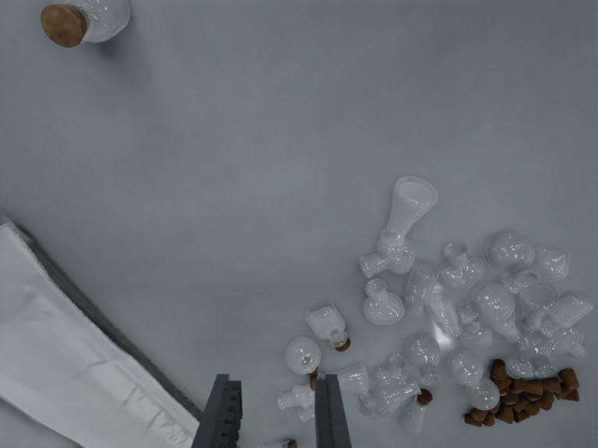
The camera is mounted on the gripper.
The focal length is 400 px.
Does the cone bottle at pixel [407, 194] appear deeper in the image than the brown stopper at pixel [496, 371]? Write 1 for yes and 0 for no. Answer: 0
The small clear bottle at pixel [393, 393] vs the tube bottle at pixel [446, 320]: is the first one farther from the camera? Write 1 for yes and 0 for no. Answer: 1
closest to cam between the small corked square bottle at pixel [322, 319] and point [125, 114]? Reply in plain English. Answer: That's point [125, 114].
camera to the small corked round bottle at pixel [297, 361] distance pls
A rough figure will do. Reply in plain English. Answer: That's 20 centimeters.
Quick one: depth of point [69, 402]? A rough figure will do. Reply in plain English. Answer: 22 centimeters from the camera.
